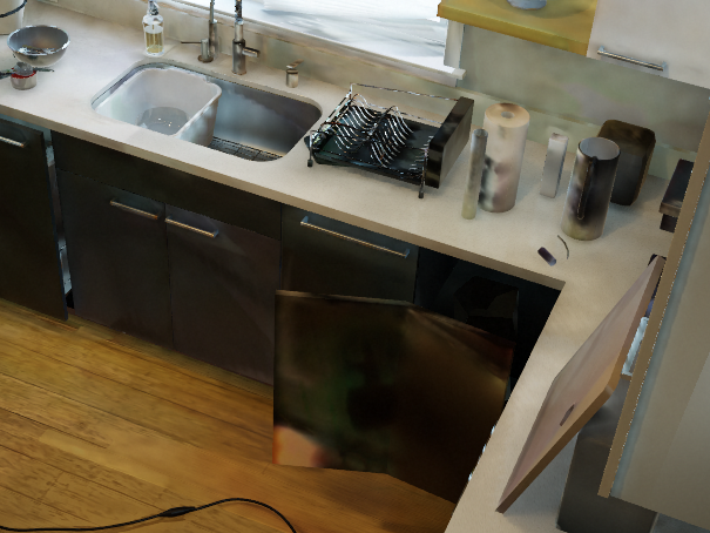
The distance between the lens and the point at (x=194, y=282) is 3.78 m.
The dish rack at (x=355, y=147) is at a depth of 3.52 m.
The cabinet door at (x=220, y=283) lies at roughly 3.73 m from the camera.
